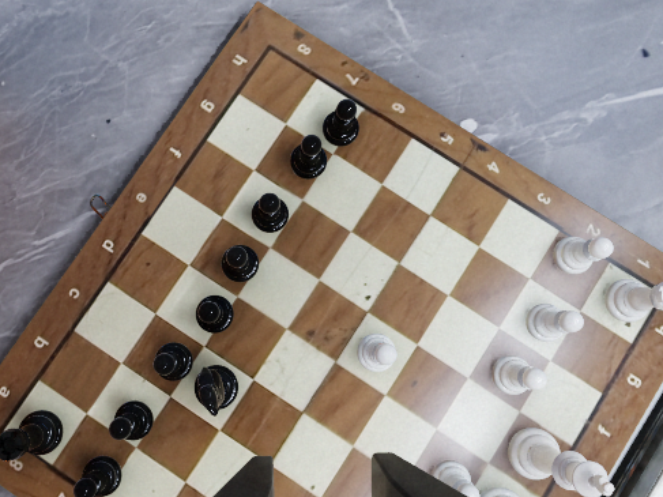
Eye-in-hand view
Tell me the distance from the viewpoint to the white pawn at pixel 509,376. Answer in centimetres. Estimated at 21.5 cm.
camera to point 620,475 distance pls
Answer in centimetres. Depth: 26.5 cm.
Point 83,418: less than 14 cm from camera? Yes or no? No
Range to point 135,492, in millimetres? 198 mm, roughly.
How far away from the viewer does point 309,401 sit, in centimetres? Point 309,401 sits about 21.3 cm away.
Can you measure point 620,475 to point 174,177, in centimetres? It comes to 26.0 cm.
